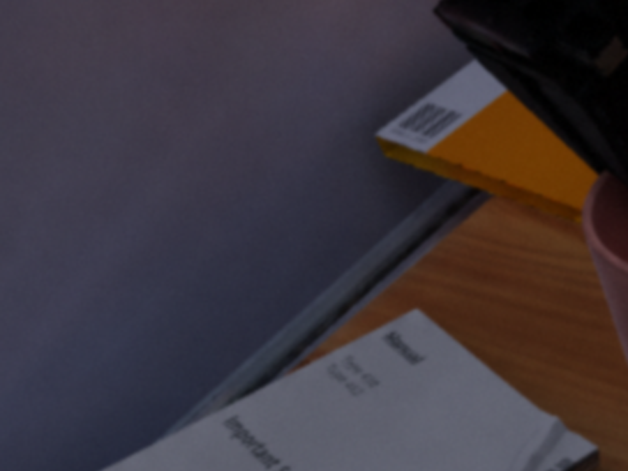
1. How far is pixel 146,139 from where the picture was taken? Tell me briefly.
Its depth is about 1.38m.
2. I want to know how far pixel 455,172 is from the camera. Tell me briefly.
The depth is 1.44m.
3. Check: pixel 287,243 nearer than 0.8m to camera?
no
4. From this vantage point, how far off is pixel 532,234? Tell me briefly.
1.38m.
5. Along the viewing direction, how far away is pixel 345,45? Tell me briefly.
I'd estimate 1.46m.
